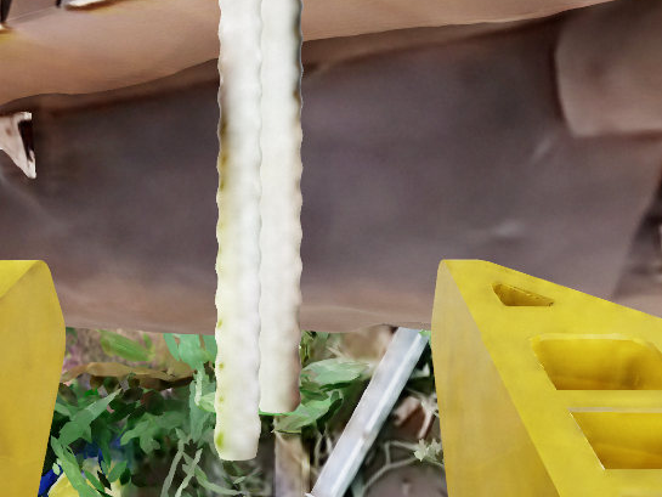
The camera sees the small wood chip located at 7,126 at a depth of 284 millimetres.
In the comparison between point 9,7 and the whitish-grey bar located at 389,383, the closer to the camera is point 9,7.
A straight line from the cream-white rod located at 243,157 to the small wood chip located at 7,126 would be 155 millimetres long.
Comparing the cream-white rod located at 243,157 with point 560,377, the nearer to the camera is point 560,377.
